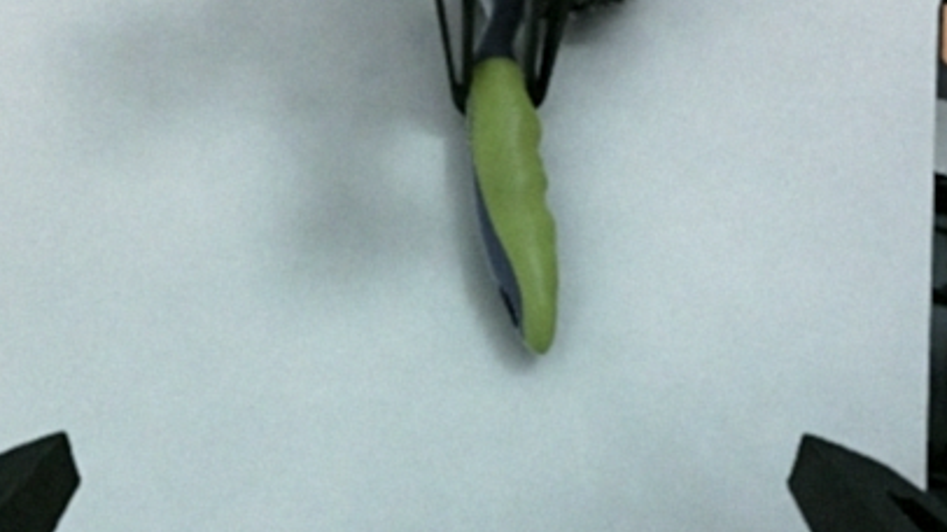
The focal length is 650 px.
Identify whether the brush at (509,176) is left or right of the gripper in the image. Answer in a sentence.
To center on the brush at (509,176), the arm must translate right.
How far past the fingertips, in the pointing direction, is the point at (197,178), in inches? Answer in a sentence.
The forward offset of the point at (197,178) from the gripper's fingertips along the gripper's pointing direction is 7.6 inches.
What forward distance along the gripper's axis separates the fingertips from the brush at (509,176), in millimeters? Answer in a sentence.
Depth-wise, along the approach, the brush at (509,176) lies in front of the fingers by 161 millimeters.
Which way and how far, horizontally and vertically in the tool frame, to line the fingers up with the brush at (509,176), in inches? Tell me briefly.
Shift 1.1 inches to the right and 0.7 inches down.
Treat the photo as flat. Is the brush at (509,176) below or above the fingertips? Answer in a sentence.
The brush at (509,176) appears above the fingertips in the photo.
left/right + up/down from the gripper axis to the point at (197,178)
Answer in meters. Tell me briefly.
You'd move 0.098 meters to the left and 0.028 meters down.
